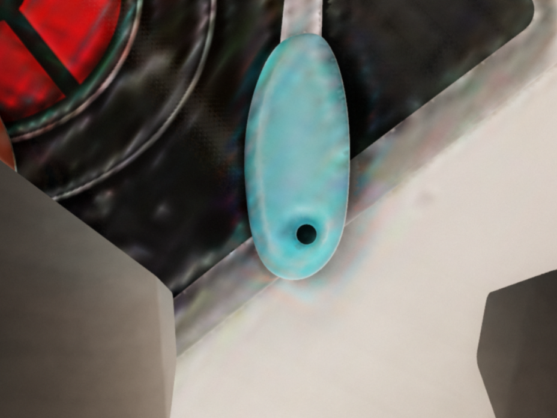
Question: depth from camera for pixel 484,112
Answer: Depth: 16.7 centimeters.

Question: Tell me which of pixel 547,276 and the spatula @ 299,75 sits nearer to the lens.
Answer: It looks like pixel 547,276 is nearer.

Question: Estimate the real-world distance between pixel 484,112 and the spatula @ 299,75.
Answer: About 4.0 centimeters, straight-line.

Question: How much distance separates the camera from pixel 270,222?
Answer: 15.3 centimeters from the camera.

